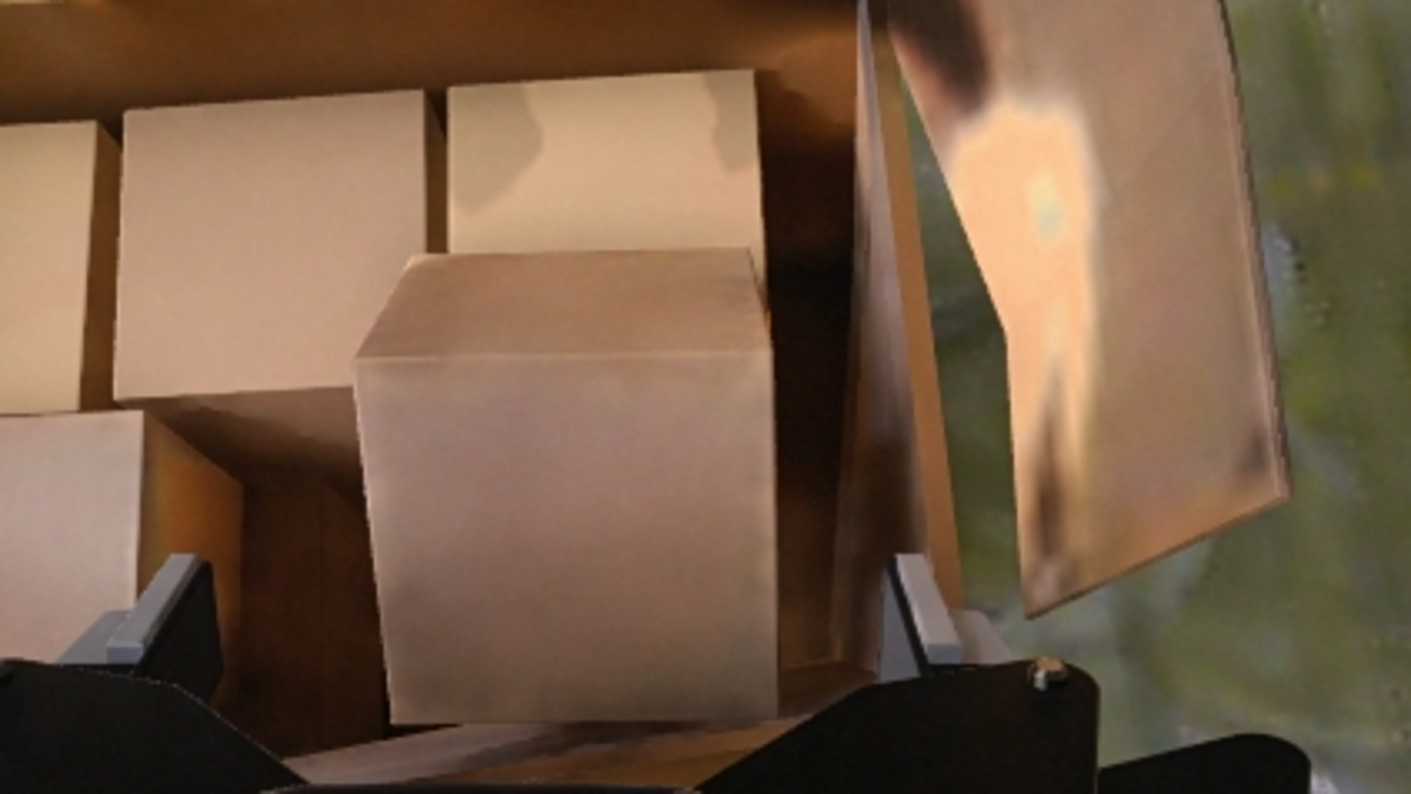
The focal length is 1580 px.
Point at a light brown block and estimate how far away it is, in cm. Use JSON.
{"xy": [568, 425], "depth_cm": 21.6}
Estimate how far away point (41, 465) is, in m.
0.267
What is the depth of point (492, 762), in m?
0.231
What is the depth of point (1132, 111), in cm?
21.2
